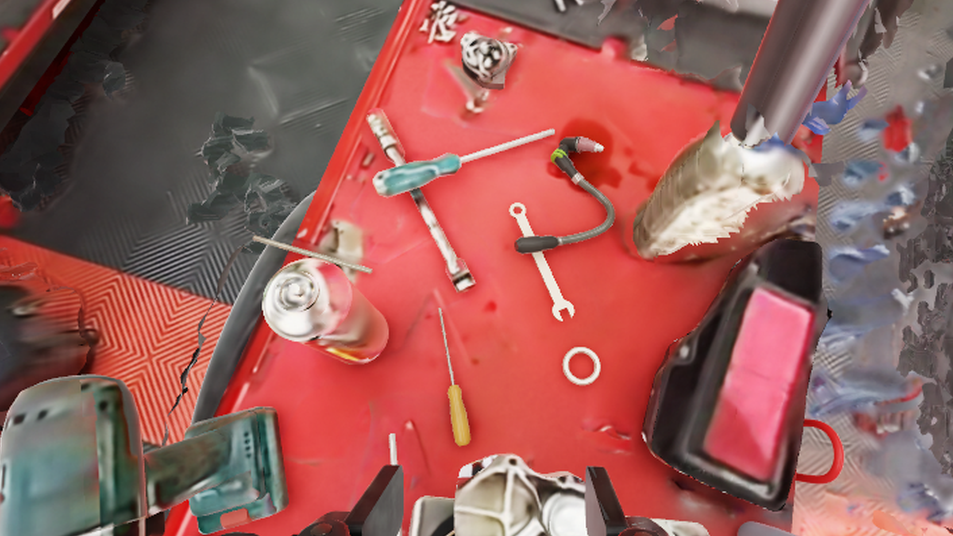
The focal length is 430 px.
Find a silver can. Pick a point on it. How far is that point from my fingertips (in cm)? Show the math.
Where the fingertips would meet: at (494, 486), depth ~ 15.7 cm
Silver can: at (317, 300), depth ~ 31.1 cm
Ahead = object depth - fingertip depth = 31.1 - 15.7 = 15.4 cm
Right of the fingertips ~ -13.3 cm
Down from the fingertips ~ -6.7 cm
Total distance = sqrt(ahead**2 + right**2 + down**2) = sqrt(15.4**2 + (-13.3)**2 + (-6.7)**2) = 21.4 cm
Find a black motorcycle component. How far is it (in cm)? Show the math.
Location: (722, 428)
Opposite edges: (710, 486), (767, 243)
Size in pixels = sqrt((767 - 710)**2 + (486 - 243)**2) = 250 px
Physical size ~ 26.9 cm
Distance from the camera = focal length * physical size / size in pixels = 430 * 26.9 / 250 = 46.3 cm
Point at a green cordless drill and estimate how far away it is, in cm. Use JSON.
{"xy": [92, 454], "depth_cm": 23.4}
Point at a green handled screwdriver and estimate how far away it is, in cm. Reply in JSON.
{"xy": [382, 185], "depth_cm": 46.1}
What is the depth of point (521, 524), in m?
0.344
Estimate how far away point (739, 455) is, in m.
0.418
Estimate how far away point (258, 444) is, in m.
0.394
